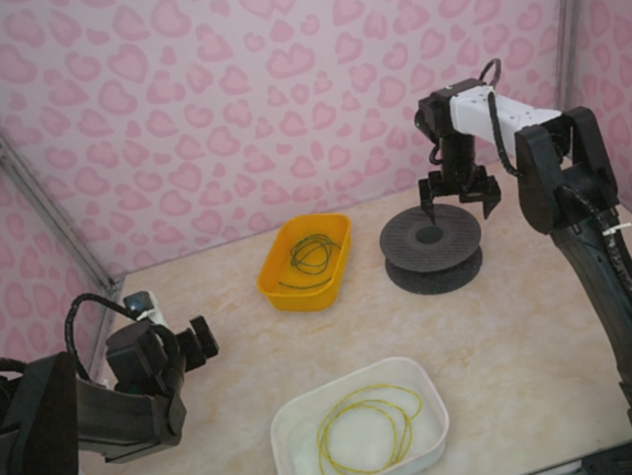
Query: How far away from the viewer does the spot at (94, 316) sit?
[A] 194.8cm
[B] 315.8cm
[C] 120.1cm
[D] 74.1cm
Result: C
Query: Check whether the distance from the camera to the dark grey spool near (425, 266) is below 70cm.
[A] No
[B] Yes
Result: A
Query: Please compute the straight-line distance between the orange bin near (275, 258) and the dark grey spool near (425, 266).
[A] 33.0cm
[B] 14.2cm
[C] 21.7cm
[D] 9.3cm
Result: A
Query: Distance of the orange bin near (275, 258) from the lens?
[A] 104.7cm
[B] 177.9cm
Result: A
Query: What's the range from the camera to the spot at (156, 136)?
[A] 106.9cm
[B] 151.6cm
Result: A
Query: Which of the spot at (507, 187) and the spot at (21, 412) is the camera farther from?
[A] the spot at (21, 412)
[B] the spot at (507, 187)
Result: B
Query: Judge whether the spot at (533, 33) lies more than 200cm away from the camera.
[A] Yes
[B] No
Result: B
Query: Guess how far the spot at (470, 41) is from the lens.
[A] 102.8cm
[B] 200.7cm
Result: A
